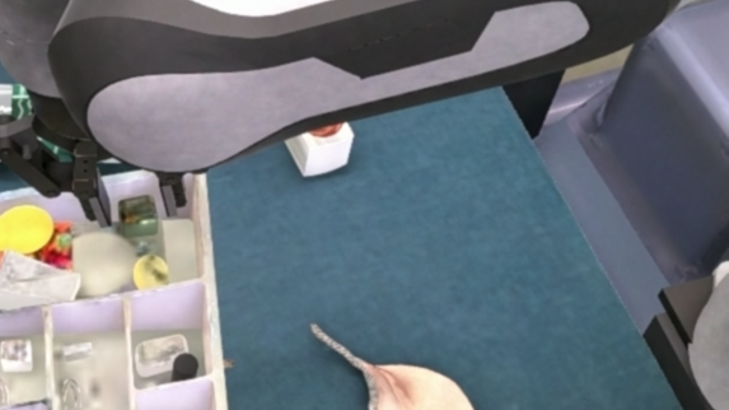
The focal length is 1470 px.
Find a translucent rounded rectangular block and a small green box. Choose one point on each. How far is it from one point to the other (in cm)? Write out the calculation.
Translucent rounded rectangular block: pixel (152, 350), depth ~ 87.8 cm
Small green box: pixel (143, 215), depth ~ 91.4 cm
Gap in the image plane ~ 8.0 cm
Depth gap = 91.4 - 87.8 = 3.6 cm
Total distance = sqrt(gap in the image plane**2 + depth gap**2) = sqrt(8.0**2 + 3.6**2) = 8.8 cm
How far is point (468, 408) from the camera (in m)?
1.08
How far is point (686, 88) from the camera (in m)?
1.29
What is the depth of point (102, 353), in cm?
89.8
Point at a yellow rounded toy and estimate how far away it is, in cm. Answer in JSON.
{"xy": [22, 232], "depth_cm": 89.6}
